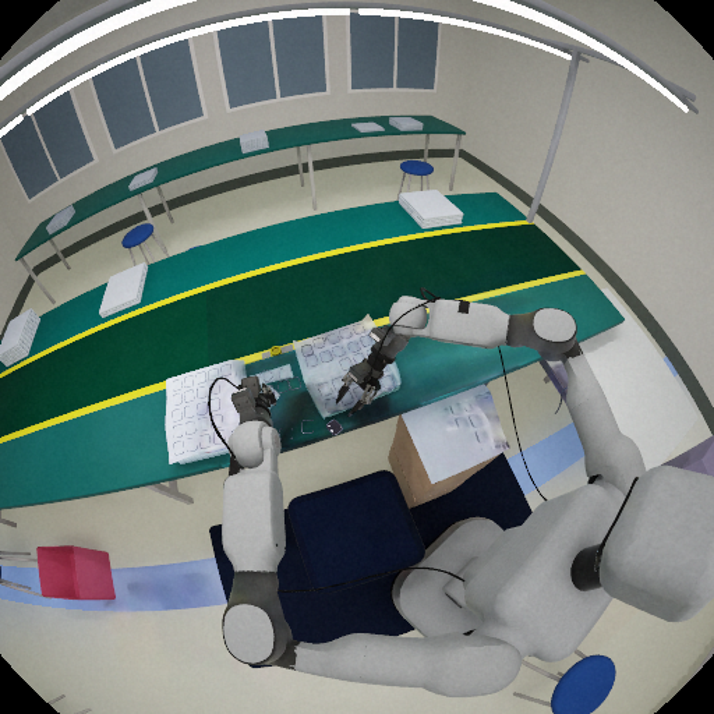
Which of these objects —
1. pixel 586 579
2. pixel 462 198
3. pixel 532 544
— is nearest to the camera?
pixel 586 579

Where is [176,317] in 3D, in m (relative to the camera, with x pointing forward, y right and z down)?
(1.186, -0.755, -0.166)

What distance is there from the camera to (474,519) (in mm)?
1208

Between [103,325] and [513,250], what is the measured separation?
2.033 metres

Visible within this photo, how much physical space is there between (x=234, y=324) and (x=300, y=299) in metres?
0.272

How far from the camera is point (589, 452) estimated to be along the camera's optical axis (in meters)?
0.495

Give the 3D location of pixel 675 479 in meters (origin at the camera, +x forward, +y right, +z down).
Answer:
(0.194, 0.329, 0.126)

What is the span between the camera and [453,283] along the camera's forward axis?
4.129 feet

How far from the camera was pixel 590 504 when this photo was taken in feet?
1.277

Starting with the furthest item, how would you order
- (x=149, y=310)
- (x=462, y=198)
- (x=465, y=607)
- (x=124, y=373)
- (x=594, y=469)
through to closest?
(x=462, y=198) → (x=149, y=310) → (x=124, y=373) → (x=465, y=607) → (x=594, y=469)

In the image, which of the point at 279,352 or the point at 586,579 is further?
the point at 279,352

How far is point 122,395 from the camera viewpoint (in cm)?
97.6

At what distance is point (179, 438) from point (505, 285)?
1.367 meters

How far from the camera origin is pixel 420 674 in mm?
283

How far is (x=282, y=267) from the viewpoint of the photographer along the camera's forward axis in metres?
1.330

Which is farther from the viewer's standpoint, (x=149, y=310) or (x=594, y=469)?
(x=149, y=310)

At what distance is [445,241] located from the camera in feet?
4.683

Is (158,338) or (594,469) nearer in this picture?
(594,469)

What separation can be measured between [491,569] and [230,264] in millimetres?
1473

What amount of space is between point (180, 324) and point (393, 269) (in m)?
0.915

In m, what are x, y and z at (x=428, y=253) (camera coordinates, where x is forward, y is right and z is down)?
(1.374, 0.325, -0.471)

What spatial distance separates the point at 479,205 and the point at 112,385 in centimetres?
206.9

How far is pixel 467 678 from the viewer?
0.258 m
